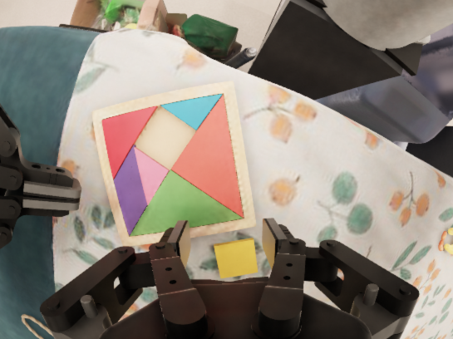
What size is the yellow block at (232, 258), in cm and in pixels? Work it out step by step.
Actual span ~ 3.5 cm
Edge pixels: (216, 261), (255, 255)
Apparent span = sqrt((255 - 216)**2 + (261 - 255)**2) = 39 px
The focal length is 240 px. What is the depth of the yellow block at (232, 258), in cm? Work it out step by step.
Depth = focal length * actual span / apparent span = 240 * 3.5 / 39 = 21.5 cm
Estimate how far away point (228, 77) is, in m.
0.181
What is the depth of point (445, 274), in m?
0.259
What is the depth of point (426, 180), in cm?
22.1
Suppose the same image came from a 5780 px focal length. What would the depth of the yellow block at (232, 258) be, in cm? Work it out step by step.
Depth = focal length * actual span / apparent span = 5780 * 3.5 / 39 = 518.7 cm
